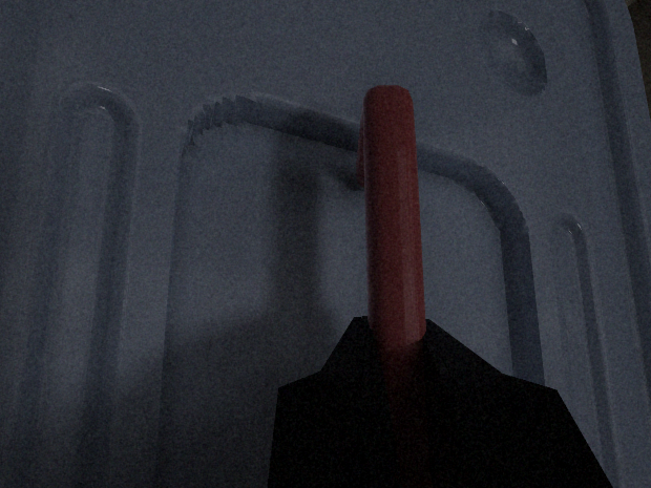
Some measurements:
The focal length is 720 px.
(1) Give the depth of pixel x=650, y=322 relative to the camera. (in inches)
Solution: Estimated at 7.0 in.
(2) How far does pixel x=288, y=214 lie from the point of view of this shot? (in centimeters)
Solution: The depth is 14.2 cm.
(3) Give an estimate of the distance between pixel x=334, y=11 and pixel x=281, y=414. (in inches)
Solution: My estimate is 4.1 in.
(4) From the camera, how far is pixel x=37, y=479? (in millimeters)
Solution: 102 mm.
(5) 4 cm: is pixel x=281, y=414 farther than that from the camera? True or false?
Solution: True.
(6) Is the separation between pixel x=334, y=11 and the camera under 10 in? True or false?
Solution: True.
